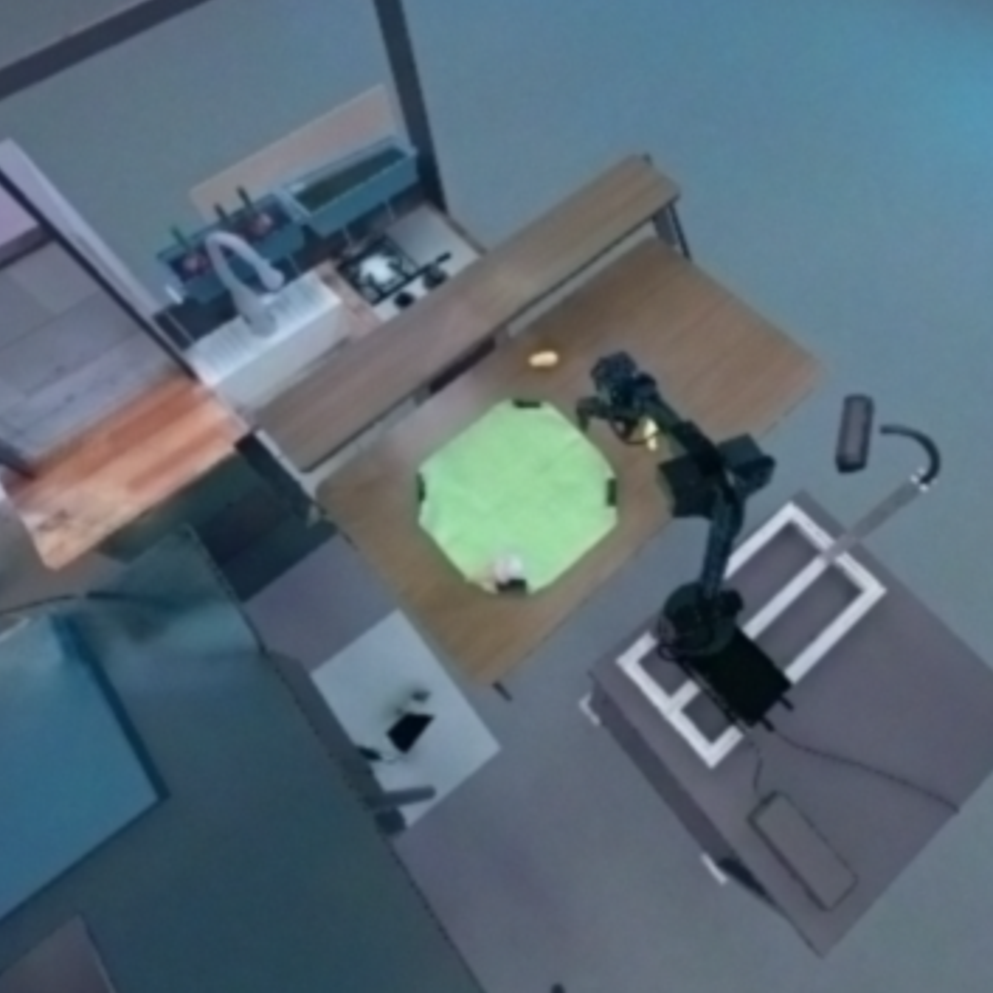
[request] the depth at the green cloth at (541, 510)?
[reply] The camera is 993 mm from the green cloth at (541, 510).
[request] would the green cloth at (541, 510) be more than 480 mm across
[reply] No
